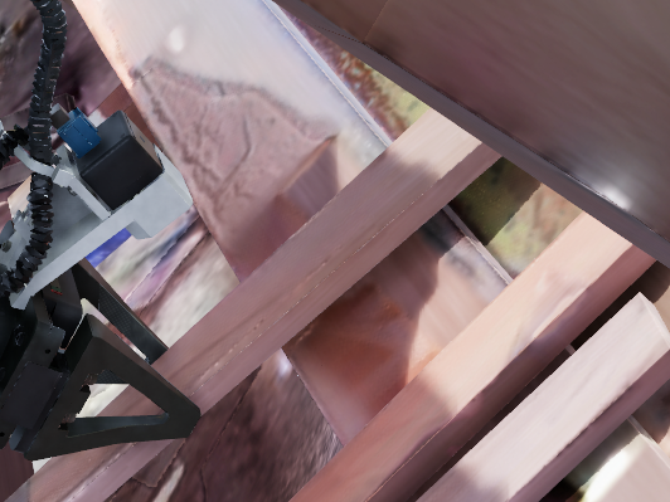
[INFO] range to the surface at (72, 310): 99.8 centimetres
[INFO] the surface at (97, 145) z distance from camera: 98.6 centimetres
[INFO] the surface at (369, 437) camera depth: 95.5 centimetres
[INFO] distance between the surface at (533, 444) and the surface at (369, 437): 9.6 centimetres
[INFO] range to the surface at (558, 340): 91.8 centimetres
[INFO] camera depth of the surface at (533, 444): 88.1 centimetres
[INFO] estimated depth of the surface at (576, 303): 91.2 centimetres
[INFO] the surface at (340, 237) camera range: 103.5 centimetres
